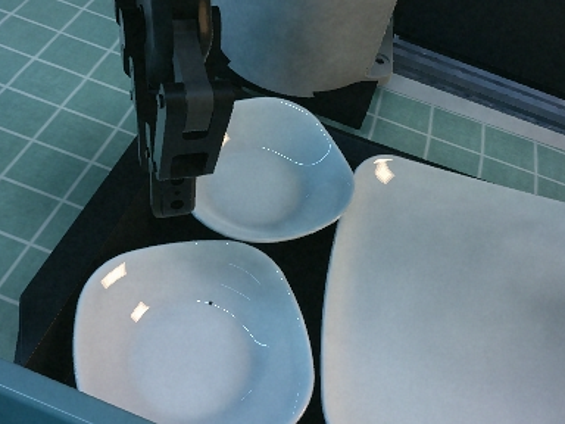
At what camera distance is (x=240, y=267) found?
1.117 ft

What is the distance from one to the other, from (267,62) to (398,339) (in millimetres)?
238

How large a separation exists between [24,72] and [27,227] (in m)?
0.154

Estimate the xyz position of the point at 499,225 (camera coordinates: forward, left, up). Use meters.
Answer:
(0.425, -0.163, -0.011)

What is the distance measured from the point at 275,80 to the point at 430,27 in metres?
0.299

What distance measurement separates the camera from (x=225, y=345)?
1.082ft

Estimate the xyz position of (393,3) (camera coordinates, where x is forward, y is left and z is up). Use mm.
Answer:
(435, -86, 162)

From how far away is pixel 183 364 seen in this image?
0.318m

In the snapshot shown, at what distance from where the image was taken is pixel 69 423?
21.1 cm

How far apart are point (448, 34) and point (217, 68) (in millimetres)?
325

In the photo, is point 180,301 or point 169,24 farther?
point 180,301

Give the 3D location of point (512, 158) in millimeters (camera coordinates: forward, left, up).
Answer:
(496, -202, 47)

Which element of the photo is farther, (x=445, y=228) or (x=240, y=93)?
(x=240, y=93)

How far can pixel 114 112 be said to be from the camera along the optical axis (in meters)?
0.435

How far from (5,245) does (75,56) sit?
0.193 m

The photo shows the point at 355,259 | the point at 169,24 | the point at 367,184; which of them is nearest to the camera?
the point at 169,24

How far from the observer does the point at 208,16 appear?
199 millimetres

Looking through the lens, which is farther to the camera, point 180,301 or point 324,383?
point 180,301

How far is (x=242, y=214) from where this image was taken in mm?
390

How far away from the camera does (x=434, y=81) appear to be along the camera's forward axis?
0.645m

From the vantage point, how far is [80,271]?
314 mm

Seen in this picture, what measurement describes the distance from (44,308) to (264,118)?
0.701ft

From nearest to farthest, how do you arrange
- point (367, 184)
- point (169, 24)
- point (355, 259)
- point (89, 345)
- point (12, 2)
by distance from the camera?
point (169, 24)
point (89, 345)
point (355, 259)
point (367, 184)
point (12, 2)
